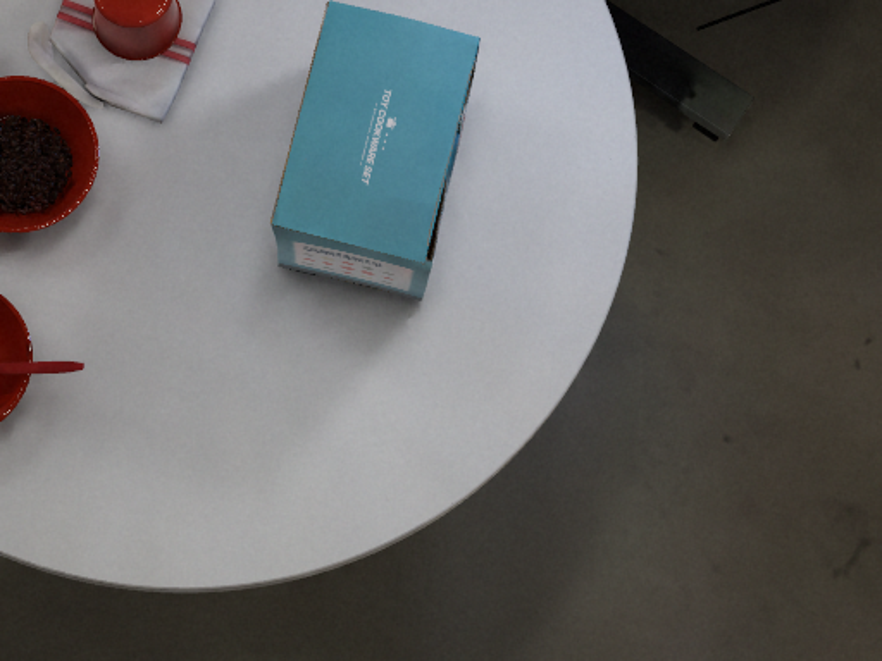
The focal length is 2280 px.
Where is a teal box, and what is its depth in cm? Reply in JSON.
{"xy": [352, 112], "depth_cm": 215.7}
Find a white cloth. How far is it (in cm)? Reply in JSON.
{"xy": [73, 37], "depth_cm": 232.2}
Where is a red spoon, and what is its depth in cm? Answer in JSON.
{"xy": [45, 367], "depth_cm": 217.4}
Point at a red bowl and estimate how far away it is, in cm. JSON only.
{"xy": [85, 157], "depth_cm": 226.9}
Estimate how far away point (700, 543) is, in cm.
299.2
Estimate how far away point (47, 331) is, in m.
2.255
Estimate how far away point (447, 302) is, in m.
2.291
